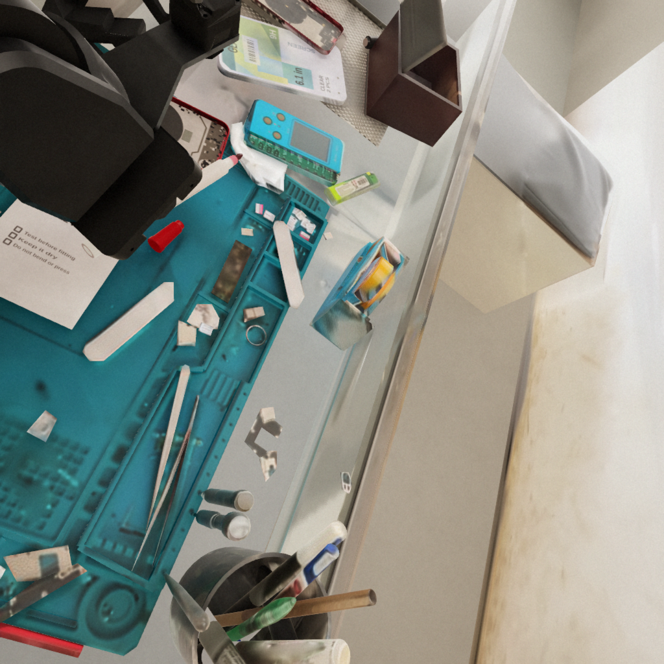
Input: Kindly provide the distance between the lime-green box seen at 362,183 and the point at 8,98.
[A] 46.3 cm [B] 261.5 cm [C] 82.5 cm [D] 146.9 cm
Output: A
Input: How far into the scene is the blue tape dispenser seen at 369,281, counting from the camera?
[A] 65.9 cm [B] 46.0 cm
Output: B
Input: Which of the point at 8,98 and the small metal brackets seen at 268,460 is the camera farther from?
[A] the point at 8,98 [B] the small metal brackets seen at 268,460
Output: B
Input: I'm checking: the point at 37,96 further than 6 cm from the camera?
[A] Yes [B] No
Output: A
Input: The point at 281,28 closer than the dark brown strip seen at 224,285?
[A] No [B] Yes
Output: A
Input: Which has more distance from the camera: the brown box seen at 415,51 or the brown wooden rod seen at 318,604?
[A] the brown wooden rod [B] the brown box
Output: B
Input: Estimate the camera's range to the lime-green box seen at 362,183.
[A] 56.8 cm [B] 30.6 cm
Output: A
